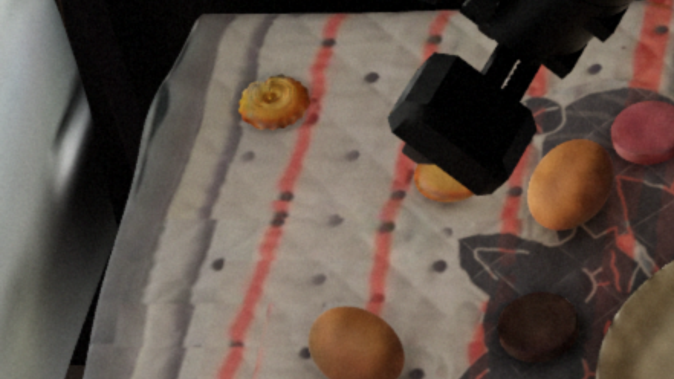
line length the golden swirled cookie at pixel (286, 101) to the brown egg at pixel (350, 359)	0.2 meters
